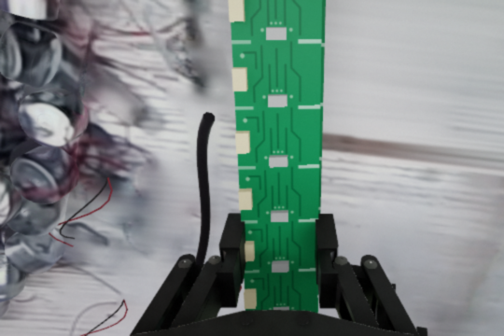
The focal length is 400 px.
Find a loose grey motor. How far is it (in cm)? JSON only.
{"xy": [41, 49], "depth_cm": 16.0}
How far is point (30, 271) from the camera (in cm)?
20.3
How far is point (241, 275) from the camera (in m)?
0.151
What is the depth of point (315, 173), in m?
0.152
